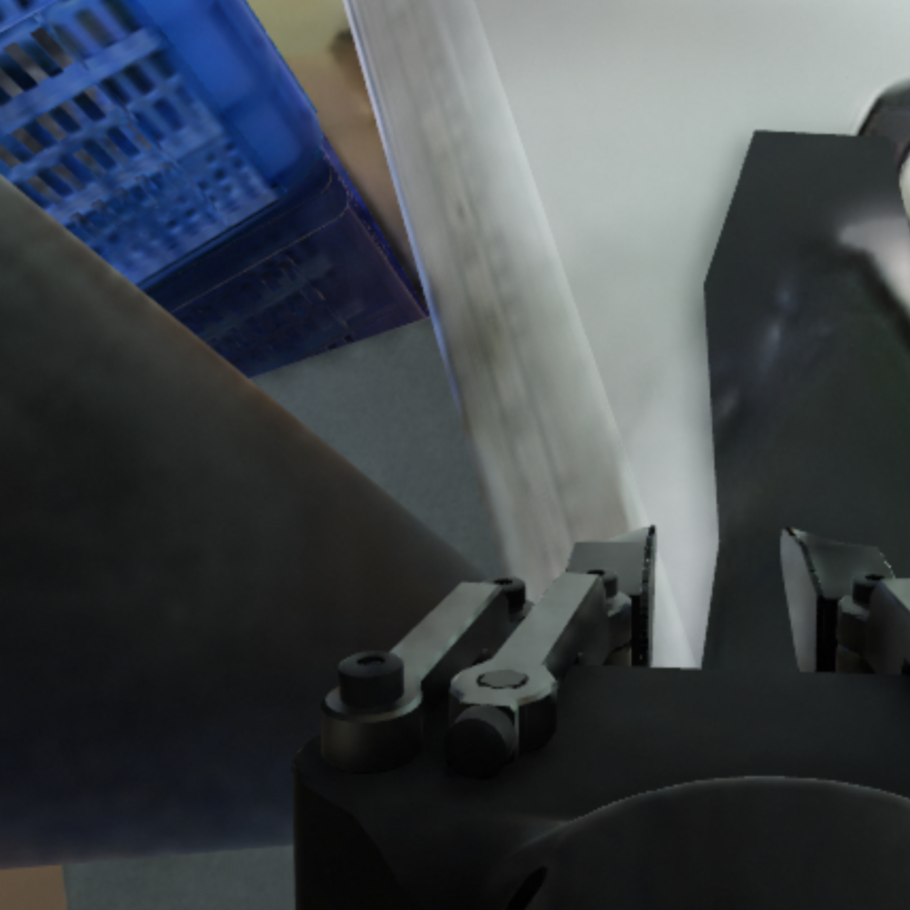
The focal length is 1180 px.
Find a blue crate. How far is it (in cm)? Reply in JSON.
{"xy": [332, 215], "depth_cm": 87.2}
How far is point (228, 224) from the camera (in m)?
0.828
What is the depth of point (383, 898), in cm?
10.6
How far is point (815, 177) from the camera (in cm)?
29.9
